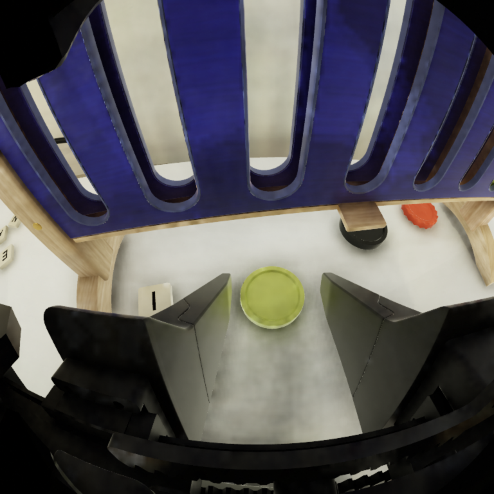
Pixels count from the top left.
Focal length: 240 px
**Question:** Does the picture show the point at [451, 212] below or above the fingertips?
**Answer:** Above.

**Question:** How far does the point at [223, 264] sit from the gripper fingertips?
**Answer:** 1.5 inches.

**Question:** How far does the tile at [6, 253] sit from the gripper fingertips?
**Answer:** 9.1 inches.

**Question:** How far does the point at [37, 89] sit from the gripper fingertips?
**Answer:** 12.1 inches.

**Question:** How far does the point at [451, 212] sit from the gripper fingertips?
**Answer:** 6.7 inches.

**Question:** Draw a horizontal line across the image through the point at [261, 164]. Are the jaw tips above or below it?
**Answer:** Below.

